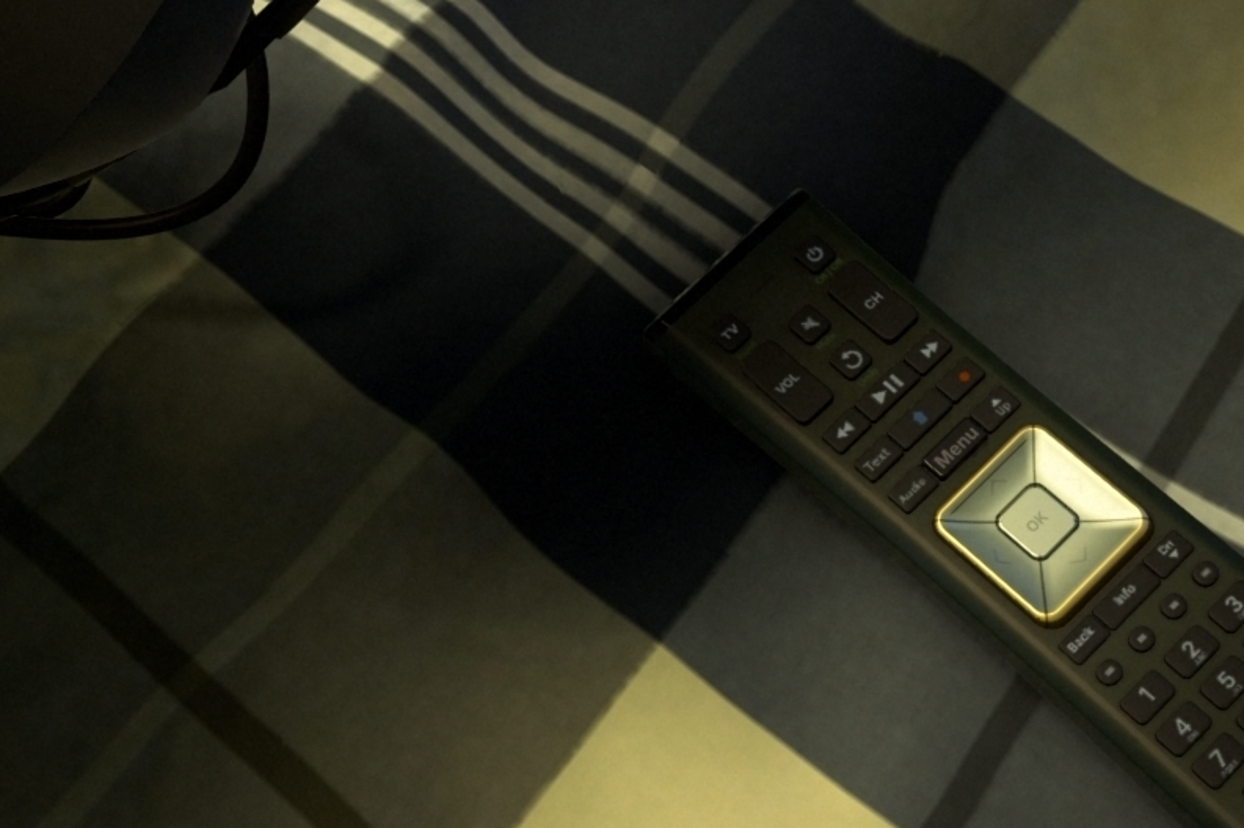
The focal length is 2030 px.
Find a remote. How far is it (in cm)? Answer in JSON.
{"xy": [1177, 607], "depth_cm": 40.8}
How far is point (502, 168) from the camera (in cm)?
50.8
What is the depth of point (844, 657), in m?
0.446
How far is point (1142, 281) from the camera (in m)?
0.472
